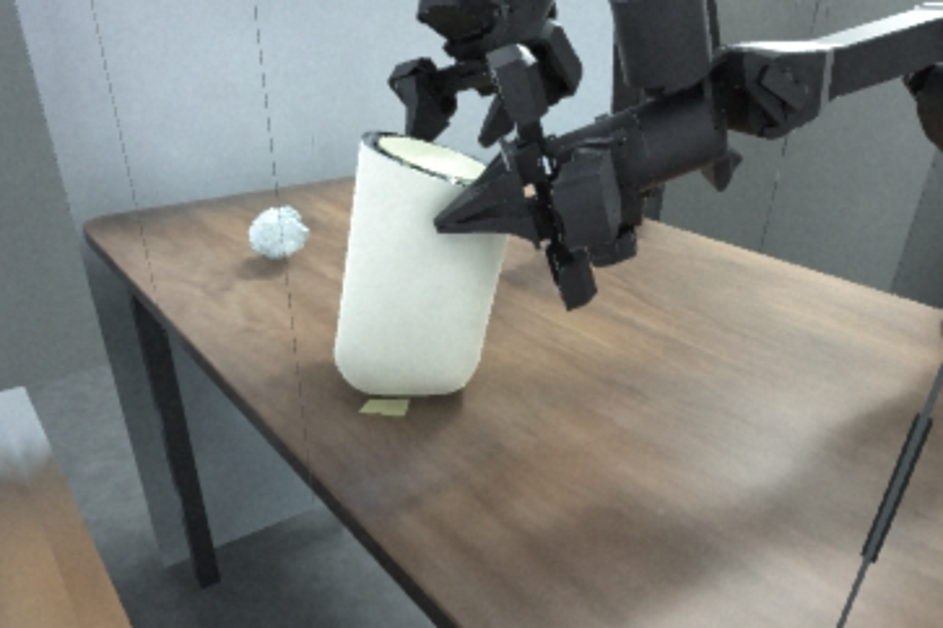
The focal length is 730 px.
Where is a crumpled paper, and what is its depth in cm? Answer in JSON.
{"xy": [292, 227], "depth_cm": 92.3}
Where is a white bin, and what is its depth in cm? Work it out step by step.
Position in the image: (427, 299)
Endpoints: (408, 394), (440, 145)
Apparent span = √((440 − 408)² + (394 − 145)²) = 251 px
Physical span ≈ 21.2 cm
Distance from the camera = focal length × physical span ÷ apparent span = 730 × 21.2 ÷ 251 = 61.7 cm
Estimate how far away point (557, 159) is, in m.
0.496
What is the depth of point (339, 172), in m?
1.364
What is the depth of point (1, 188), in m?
1.955
